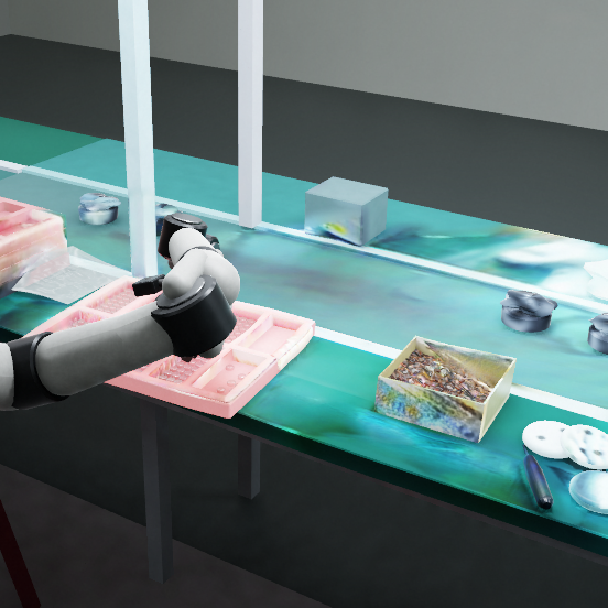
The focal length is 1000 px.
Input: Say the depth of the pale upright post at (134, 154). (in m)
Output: About 1.84 m from the camera.
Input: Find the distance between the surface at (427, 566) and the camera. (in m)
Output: Roughly 2.37 m.
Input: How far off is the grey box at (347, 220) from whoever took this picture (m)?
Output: About 2.15 m.
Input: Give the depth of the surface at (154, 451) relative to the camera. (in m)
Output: Its depth is about 2.13 m.
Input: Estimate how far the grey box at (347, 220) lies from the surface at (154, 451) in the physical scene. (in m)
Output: Roughly 0.64 m.
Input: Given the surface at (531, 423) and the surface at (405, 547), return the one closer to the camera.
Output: I'd say the surface at (531, 423).
